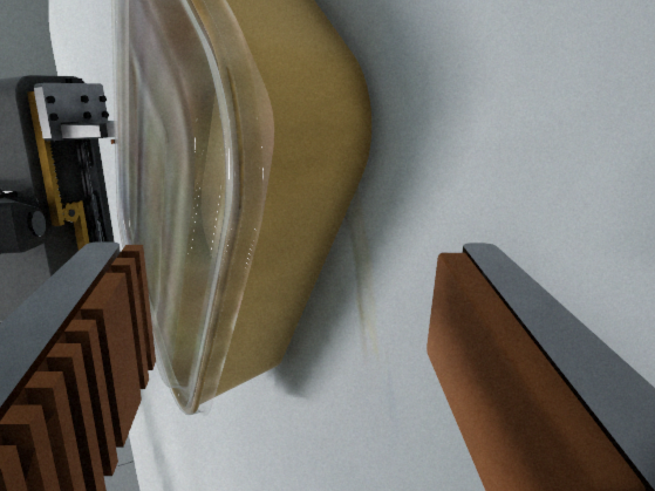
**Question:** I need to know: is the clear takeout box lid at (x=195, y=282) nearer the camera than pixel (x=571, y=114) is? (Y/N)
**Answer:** N

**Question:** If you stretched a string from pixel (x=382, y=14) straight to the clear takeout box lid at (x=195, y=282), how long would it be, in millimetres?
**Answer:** Approx. 86 millimetres

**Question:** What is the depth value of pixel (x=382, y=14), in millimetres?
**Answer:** Approx. 135 millimetres

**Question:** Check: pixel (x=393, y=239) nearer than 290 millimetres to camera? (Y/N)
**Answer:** Y

